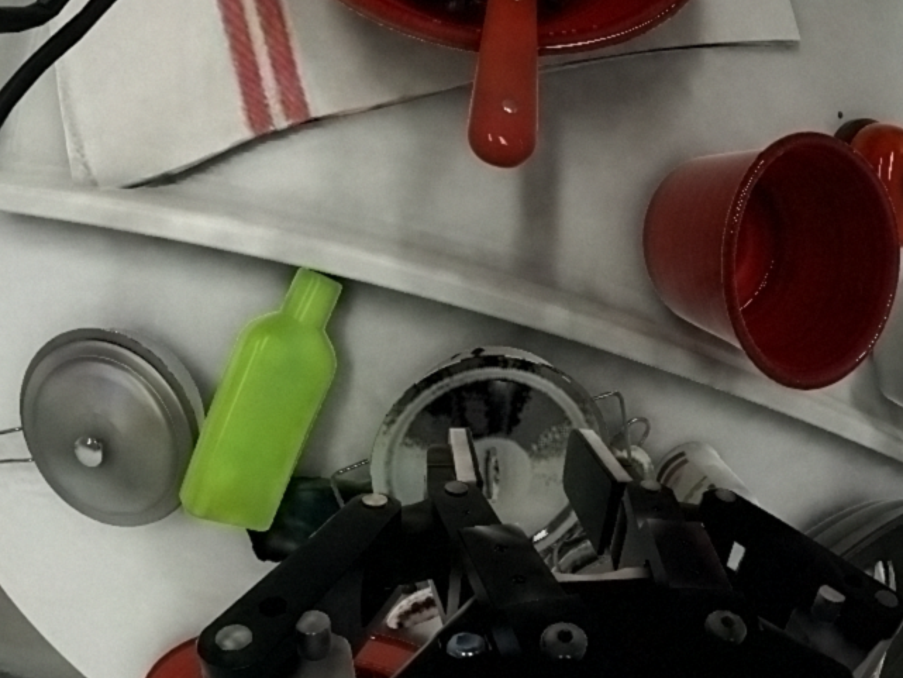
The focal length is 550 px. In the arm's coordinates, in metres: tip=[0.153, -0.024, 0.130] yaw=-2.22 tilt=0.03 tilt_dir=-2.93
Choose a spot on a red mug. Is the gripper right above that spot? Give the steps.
Red mug: at (812, 272)
Going straight down, the gripper lands at: (493, 404)
Gap right in the picture ≈ 0.147 m
Gap up in the picture ≈ 0.065 m
Picture right, in the arm's axes = (cos(yaw), sin(yaw)) = (cos(-2.22), sin(-2.22)) = (-0.605, -0.797)
Picture up, in the arm's axes = (-sin(yaw), cos(yaw)) = (0.797, -0.605)
Move = gap right × picture right + gap up × picture up = 0.147 × (-0.605, -0.797) + 0.065 × (0.797, -0.605) = (-0.037, -0.156) m
Target = tip + move = (0.153, -0.024) + (-0.037, -0.156) = (0.116, -0.180) m
Length of the move = √((-0.037)² + (-0.156)²) = 0.160 m
Lined up (within 0.02 m)? 0.160 ≥ 0.02, so no
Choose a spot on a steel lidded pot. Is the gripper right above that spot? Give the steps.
Steel lidded pot: at (144, 348)
Going straight down, the gripper lands at: (493, 404)
Gap right in the picture ≈ -0.146 m
Gap up in the picture ≈ 0.020 m
Picture right, in the arm's axes = (cos(yaw), sin(yaw)) = (cos(-2.22), sin(-2.22)) = (-0.605, -0.797)
Picture up, in the arm's axes = (-sin(yaw), cos(yaw)) = (0.797, -0.605)
Move = gap right × picture right + gap up × picture up = -0.146 × (-0.605, -0.797) + 0.020 × (0.797, -0.605) = (0.104, 0.104) m
Target = tip + move = (0.153, -0.024) + (0.104, 0.104) = (0.257, 0.080) m
Length of the move = √(0.104² + 0.104²) = 0.147 m
Lined up (within 0.02 m)? 0.147 ≥ 0.02, so no
